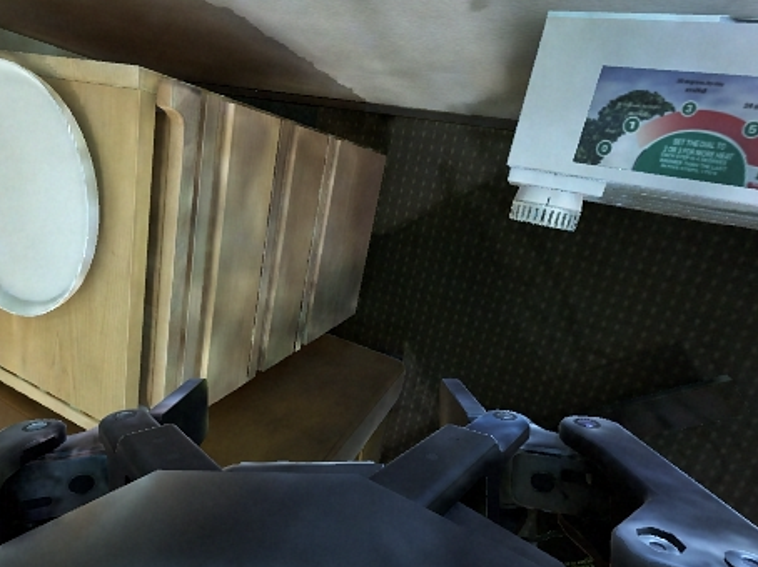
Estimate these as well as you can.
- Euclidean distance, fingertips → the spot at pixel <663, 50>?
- 14.3 inches
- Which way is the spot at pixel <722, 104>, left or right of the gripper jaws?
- right
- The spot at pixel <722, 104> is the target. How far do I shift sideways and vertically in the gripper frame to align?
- right 11.2 inches and up 6.6 inches
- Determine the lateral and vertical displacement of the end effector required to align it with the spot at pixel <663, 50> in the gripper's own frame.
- right 9.8 inches and up 8.3 inches
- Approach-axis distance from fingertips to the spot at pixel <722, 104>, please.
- 5.8 inches
